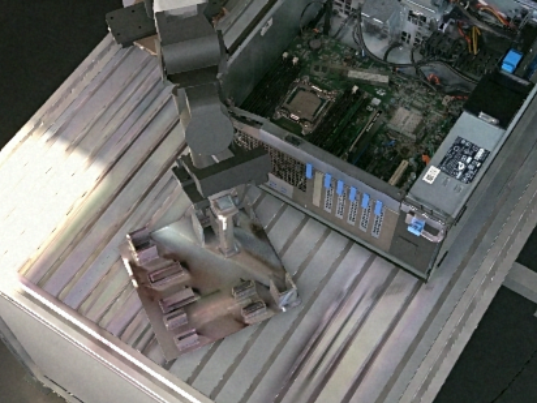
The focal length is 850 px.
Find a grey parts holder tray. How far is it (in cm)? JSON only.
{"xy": [203, 283], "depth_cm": 129.0}
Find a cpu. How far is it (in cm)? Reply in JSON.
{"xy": [305, 103], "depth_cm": 140.0}
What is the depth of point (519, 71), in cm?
126.1
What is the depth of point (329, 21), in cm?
148.8
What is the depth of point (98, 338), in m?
1.275
